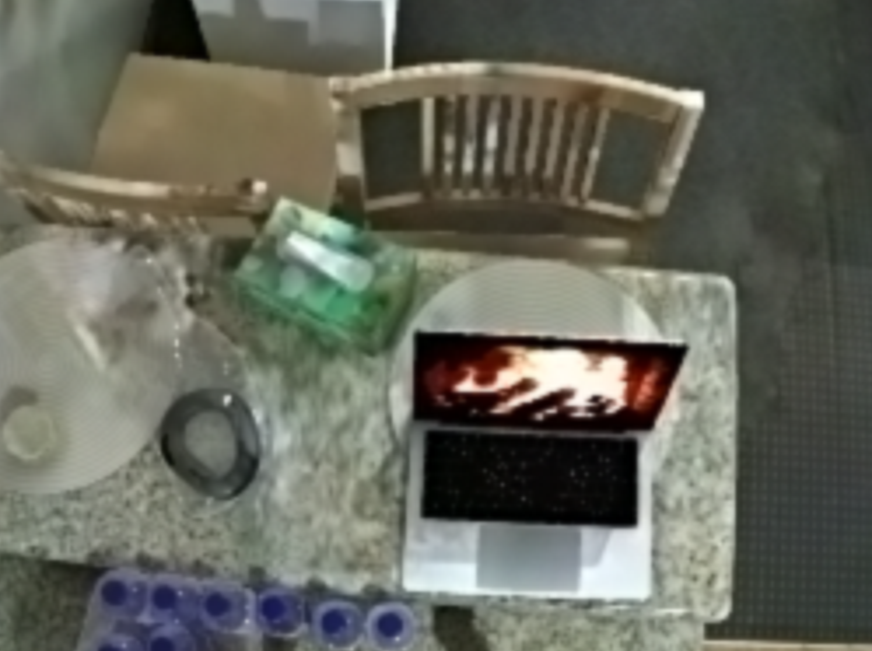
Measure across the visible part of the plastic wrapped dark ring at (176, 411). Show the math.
Physical span ≈ 16.4 cm
Edge pixels: (126, 409), (234, 346)
Apparent span = √((234 − 126)² + (409 − 346)²) = 125 px
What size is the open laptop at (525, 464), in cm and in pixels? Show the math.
Physical span ≈ 31.0 cm
Edge pixels: (410, 459), (650, 471)
Apparent span = √((650 − 410)² + (471 − 459)²) = 240 px
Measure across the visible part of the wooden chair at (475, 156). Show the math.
Physical span ≈ 50.9 cm
Edge pixels: (336, 144), (678, 174)
Apparent span = √((678 − 336)² + (174 − 144)²) = 343 px
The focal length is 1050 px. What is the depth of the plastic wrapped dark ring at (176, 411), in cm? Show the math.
Depth = focal length × physical span ÷ apparent span = 1050 × 16.4 ÷ 125 = 137.8 cm
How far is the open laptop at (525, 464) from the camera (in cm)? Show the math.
Depth = focal length × physical span ÷ apparent span = 1050 × 31.0 ÷ 240 = 135.6 cm
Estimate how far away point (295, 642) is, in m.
1.392
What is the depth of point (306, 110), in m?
1.830
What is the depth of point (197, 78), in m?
1.870
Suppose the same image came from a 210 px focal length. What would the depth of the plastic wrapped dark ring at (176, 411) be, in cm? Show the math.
Depth = focal length × physical span ÷ apparent span = 210 × 16.4 ÷ 125 = 27.6 cm
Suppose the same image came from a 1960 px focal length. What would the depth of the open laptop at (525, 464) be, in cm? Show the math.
Depth = focal length × physical span ÷ apparent span = 1960 × 31.0 ÷ 240 = 253.2 cm
